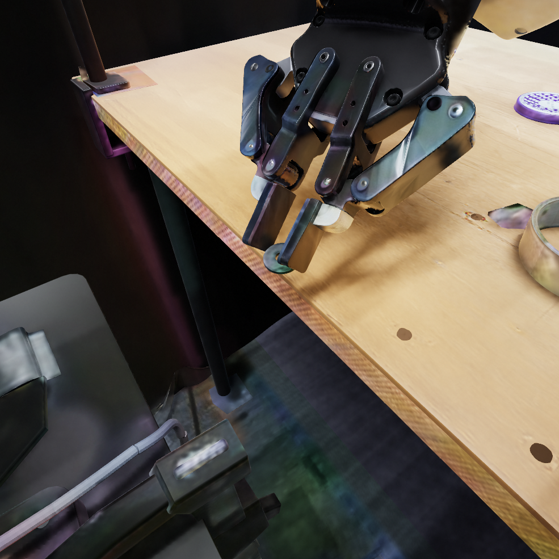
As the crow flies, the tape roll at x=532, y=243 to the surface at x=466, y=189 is 9.0cm.
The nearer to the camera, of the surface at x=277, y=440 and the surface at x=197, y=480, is the surface at x=197, y=480.
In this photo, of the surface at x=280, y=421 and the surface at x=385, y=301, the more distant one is the surface at x=280, y=421.
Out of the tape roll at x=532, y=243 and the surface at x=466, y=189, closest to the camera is the tape roll at x=532, y=243.
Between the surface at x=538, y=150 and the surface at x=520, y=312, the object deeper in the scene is the surface at x=538, y=150.
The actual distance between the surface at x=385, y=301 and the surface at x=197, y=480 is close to 14.6cm.
